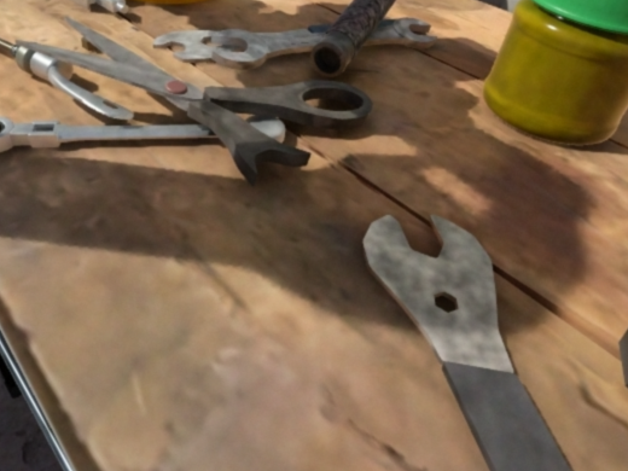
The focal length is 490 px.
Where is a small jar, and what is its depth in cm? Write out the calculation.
Pixel: (552, 103)
Edge pixels: (554, 142), (586, 26)
Span in the image = sqrt((586 - 554)**2 + (142 - 26)**2) = 120 px
Physical span ~ 6.0 cm
Distance from the camera = focal length * physical span / span in the image = 490 * 6.0 / 120 = 24.5 cm
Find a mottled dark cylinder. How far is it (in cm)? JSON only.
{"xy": [371, 5], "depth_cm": 31.5}
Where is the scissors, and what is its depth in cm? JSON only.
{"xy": [253, 141], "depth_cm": 21.1}
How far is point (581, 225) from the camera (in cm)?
21.7
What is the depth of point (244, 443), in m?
0.13
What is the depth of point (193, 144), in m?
0.23
